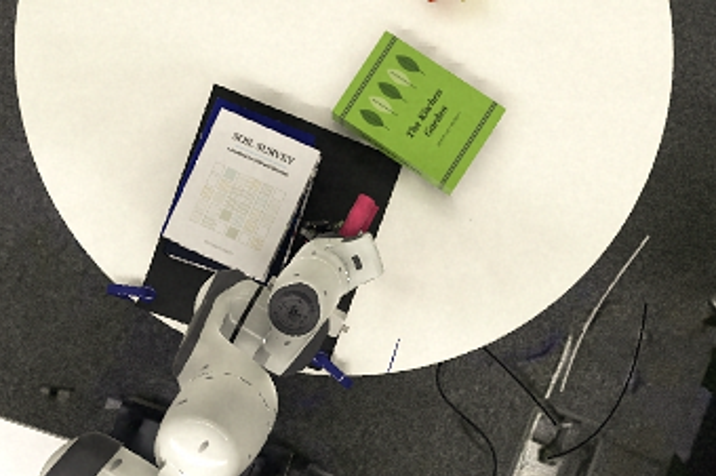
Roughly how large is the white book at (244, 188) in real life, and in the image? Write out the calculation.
Physical span ≈ 23.6 cm
Edges: (212, 259), (272, 130)
Span in pixels = √((272 - 212)² + (259 - 130)²) = 142 px
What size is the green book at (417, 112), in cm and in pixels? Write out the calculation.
Physical span ≈ 25.3 cm
Edges: (357, 73), (477, 152)
Span in pixels = √((477 - 357)² + (152 - 73)²) = 144 px
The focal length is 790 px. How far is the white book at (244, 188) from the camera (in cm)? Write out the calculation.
Depth = focal length × physical span / span in pixels = 790 × 23.6 / 142 = 131.3 cm
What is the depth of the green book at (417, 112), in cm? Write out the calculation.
Depth = focal length × physical span / span in pixels = 790 × 25.3 / 144 = 138.8 cm
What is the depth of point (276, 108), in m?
1.44
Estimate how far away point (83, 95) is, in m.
1.43
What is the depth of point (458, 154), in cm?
139.2
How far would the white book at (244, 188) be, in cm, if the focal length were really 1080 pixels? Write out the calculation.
Depth = focal length × physical span / span in pixels = 1080 × 23.6 / 142 = 179.5 cm
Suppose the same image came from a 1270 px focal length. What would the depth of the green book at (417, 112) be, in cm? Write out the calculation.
Depth = focal length × physical span / span in pixels = 1270 × 25.3 / 144 = 223.1 cm
